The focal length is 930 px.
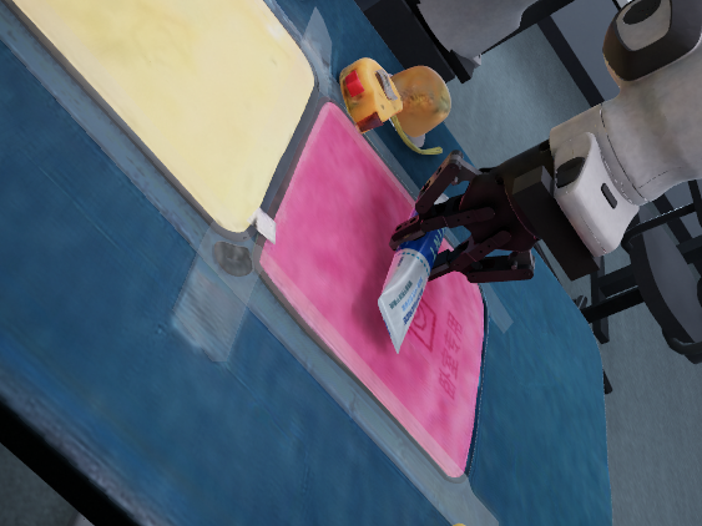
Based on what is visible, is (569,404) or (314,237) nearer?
(314,237)

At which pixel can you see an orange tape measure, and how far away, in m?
(358, 82), 0.916 m

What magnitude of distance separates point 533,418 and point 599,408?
0.702 ft

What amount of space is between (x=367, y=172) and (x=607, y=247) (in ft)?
0.91

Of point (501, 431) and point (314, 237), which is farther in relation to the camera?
point (501, 431)

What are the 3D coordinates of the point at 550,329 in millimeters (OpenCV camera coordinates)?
(245, 82, 1148)

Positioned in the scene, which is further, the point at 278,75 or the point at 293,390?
the point at 278,75

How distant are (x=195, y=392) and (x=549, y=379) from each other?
592 millimetres

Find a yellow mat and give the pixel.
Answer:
(185, 65)

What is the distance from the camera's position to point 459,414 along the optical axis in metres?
0.85

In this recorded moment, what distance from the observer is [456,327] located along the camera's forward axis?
3.019 ft

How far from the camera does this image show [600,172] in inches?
27.90

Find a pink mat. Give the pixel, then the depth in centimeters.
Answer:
[306, 202], 78.9 centimeters

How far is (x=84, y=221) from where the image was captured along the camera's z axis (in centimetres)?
57.0

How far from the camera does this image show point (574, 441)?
1064 mm

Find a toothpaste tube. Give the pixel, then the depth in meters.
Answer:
[408,297], 0.781 meters

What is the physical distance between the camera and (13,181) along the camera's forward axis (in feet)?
1.76

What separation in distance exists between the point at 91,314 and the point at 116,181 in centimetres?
10.6

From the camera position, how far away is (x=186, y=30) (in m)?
0.74

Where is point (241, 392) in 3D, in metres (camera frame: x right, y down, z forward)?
(-0.074, 0.087, 0.625)

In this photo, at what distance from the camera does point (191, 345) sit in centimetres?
60.3
